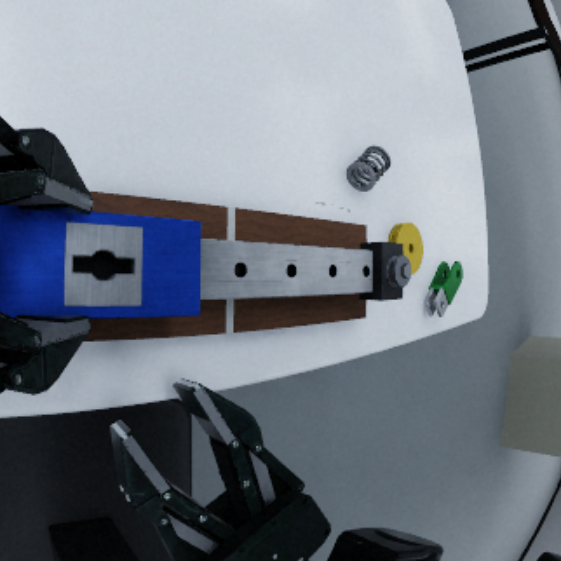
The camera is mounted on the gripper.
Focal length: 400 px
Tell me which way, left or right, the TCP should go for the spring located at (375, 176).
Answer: right
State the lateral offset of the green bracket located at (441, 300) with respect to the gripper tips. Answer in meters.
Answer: 0.289 meters to the right
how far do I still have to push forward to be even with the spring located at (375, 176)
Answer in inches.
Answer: 7.7 inches
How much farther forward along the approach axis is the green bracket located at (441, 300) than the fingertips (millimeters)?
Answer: 293 millimeters
